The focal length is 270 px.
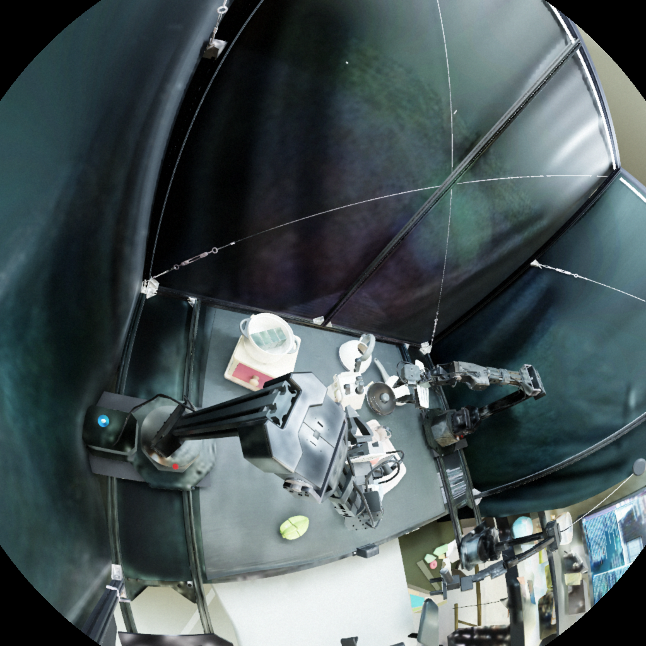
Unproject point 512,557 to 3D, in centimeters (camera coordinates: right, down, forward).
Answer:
(54.9, 68.1, 42.6)

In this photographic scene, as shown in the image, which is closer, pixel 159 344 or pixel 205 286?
pixel 159 344

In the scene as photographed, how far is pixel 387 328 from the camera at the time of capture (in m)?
1.086

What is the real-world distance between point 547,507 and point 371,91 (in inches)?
56.82

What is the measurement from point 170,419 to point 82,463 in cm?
19.5

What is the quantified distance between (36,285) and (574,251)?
4.623 ft

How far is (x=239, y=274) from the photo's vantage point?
0.723 m

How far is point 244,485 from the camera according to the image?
0.523 meters

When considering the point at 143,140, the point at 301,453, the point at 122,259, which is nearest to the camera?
the point at 301,453

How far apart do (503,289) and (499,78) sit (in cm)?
83.3

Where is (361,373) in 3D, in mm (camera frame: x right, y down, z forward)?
(136, 176, 929)

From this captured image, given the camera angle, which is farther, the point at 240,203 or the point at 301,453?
the point at 240,203

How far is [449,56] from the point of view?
308 mm

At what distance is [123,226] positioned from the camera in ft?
1.035

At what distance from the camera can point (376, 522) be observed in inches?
24.09

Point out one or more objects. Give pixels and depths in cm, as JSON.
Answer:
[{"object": "white pot", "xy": [269, 354], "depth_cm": 58.3}, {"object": "dark pot lid", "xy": [378, 398], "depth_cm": 85.0}]

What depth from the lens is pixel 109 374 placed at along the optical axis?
1.488 feet

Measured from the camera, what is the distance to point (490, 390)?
966mm
